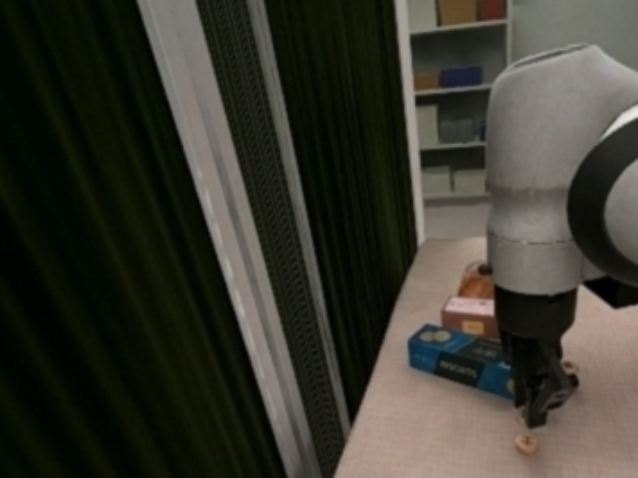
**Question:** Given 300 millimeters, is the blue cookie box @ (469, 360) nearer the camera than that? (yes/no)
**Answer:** no

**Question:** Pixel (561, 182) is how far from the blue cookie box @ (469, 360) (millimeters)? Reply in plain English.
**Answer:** approx 316 millimeters

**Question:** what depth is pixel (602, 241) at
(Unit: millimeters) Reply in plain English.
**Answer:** The depth is 193 millimeters.

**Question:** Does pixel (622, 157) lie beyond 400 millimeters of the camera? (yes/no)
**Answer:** no

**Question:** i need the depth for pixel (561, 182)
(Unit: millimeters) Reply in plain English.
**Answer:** Roughly 272 millimeters from the viewpoint.

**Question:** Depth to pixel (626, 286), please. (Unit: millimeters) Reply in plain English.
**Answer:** Looks like 294 millimeters.

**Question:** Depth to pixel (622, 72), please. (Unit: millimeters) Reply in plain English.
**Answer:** I'd say 249 millimeters.

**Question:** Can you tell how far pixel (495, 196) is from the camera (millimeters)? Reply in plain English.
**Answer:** Close to 318 millimeters.

